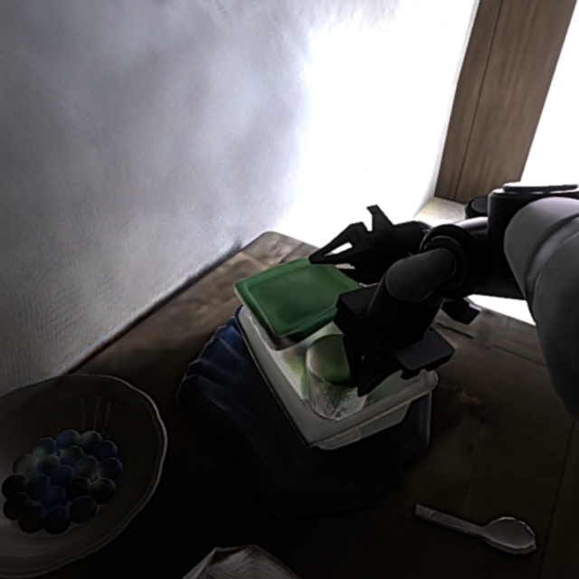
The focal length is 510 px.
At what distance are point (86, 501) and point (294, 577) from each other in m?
0.208

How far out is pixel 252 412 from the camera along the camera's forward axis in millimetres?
581

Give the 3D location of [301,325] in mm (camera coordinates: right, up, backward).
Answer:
(13, -39, -567)

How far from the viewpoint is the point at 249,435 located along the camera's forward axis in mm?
545

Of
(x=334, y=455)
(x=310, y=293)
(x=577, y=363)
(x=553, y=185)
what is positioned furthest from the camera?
(x=310, y=293)

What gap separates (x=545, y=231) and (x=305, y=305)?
38.2cm

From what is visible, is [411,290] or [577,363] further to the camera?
[411,290]

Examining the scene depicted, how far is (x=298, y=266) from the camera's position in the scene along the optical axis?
25.84 inches

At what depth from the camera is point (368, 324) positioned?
465 mm

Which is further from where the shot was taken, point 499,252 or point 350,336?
point 350,336

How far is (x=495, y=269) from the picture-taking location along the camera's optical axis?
1.151 ft

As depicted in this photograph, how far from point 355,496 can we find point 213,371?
0.699 ft

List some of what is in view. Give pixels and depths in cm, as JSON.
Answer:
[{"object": "small dark ball", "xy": [76, 453], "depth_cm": 50.4}, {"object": "spoon", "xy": [517, 537], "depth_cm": 47.2}, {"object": "green lid", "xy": [290, 317], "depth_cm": 57.9}]

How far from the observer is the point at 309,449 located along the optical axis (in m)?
0.545

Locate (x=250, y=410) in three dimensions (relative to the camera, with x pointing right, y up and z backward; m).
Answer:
(-0.045, -0.137, -0.584)

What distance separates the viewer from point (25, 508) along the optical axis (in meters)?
0.459

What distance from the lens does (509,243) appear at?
290 mm

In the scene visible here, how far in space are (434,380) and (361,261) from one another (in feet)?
0.594
